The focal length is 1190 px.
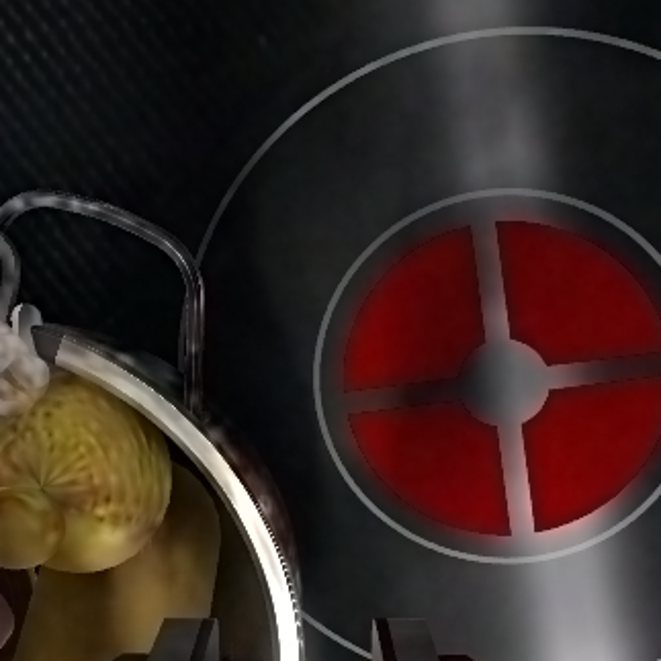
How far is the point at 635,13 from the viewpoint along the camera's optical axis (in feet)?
0.58

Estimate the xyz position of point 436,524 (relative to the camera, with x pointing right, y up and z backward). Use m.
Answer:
(0.018, -0.032, -0.194)

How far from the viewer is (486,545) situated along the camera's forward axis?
7.60 inches

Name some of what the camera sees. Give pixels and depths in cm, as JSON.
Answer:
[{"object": "yellow toy", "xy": [84, 496], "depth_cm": 16.1}]

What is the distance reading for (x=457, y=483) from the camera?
0.630 feet

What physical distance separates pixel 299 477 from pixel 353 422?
0.01 metres

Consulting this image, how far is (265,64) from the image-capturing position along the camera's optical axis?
186mm

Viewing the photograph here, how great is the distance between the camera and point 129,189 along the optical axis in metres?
0.19

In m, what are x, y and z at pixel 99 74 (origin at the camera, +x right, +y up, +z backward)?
(-0.036, 0.040, -0.191)

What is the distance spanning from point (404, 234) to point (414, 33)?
0.097ft

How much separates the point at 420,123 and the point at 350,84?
0.01 m

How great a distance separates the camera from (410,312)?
189mm

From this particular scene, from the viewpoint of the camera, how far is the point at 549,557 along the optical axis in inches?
7.54

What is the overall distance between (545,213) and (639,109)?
0.02m

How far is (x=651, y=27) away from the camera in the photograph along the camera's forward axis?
17.7 cm
